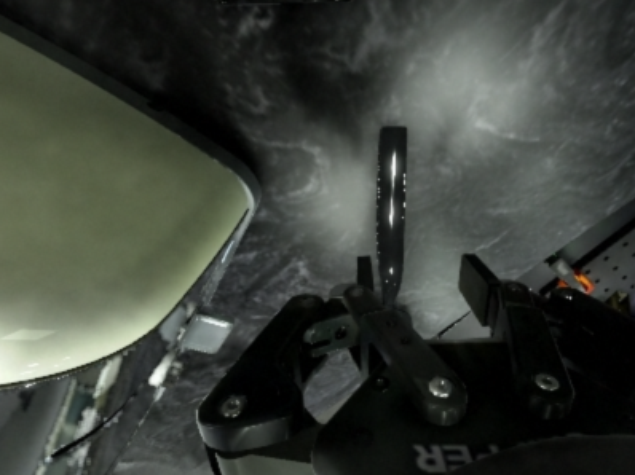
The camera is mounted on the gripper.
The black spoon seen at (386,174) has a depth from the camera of 8.7 in.
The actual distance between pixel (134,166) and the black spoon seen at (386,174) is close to 5.6 in.
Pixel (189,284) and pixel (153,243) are 0.8 in apart.
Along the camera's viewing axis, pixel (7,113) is 5.9 in out.
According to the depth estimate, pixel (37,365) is 4.0 in from the camera.
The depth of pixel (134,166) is 6.5 in.
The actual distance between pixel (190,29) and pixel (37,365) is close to 7.1 in.
